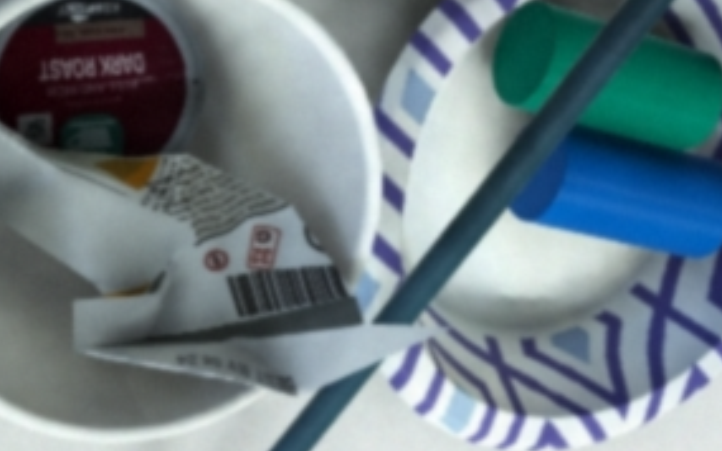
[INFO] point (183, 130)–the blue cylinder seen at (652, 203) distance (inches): 6
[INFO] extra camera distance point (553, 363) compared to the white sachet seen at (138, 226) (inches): 6
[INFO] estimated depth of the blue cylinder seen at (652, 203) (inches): 15
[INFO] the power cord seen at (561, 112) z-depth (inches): 12
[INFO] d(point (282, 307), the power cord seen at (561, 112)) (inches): 3
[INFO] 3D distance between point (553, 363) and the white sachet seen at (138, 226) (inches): 7
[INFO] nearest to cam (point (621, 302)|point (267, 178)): point (267, 178)
